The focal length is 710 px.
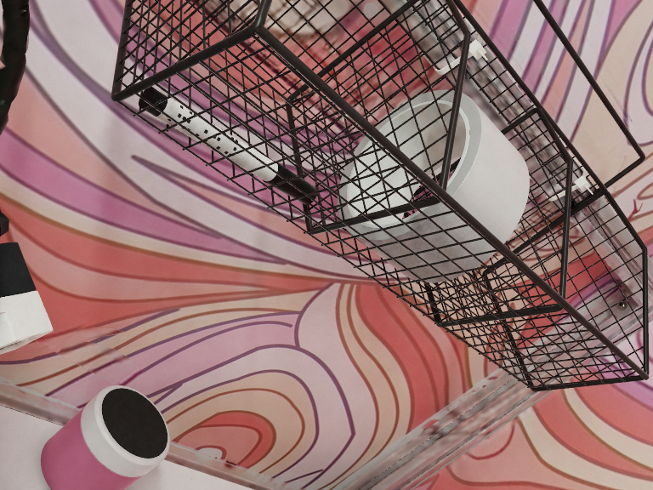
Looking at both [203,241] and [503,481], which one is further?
[503,481]

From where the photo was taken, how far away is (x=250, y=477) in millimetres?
723

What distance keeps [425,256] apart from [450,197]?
0.207 feet

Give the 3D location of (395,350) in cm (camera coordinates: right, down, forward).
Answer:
(6.4, 9.6, 64.9)

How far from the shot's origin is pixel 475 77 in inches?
17.70

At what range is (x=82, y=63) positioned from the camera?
16.18 inches

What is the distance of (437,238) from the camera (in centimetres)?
34.4

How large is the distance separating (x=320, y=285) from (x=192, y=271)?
10.4 centimetres

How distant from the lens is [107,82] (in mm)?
423

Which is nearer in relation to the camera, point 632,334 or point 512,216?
point 512,216

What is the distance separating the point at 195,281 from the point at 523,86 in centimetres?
27.3

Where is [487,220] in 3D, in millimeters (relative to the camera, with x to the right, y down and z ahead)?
(79, -12, 346)

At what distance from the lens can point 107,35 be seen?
15.91 inches

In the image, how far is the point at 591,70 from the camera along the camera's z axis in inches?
19.82

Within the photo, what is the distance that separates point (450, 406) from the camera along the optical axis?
73.5 cm

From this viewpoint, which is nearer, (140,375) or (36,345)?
(36,345)

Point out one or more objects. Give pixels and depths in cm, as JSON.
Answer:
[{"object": "short pink cylinder", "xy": [85, 444], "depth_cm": 44.2}]

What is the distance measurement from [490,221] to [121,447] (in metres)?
0.263
